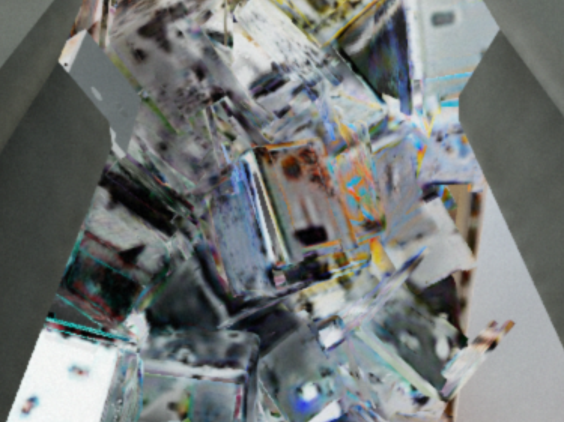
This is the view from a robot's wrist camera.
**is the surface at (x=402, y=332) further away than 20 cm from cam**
yes

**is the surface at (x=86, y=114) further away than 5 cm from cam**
yes

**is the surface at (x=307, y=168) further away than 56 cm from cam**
no

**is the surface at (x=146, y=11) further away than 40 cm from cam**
no

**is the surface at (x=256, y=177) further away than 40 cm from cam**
no

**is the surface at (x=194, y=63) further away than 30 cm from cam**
no

